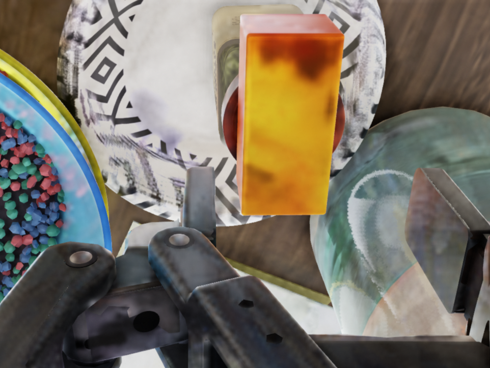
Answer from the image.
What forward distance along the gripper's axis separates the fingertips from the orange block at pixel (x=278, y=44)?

3.0 centimeters.

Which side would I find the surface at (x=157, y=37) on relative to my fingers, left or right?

Left.

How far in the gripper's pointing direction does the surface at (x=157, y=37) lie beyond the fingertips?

16.6 centimeters.

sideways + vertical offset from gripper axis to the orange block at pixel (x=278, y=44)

0.7 centimeters to the left and 3.2 centimeters up.

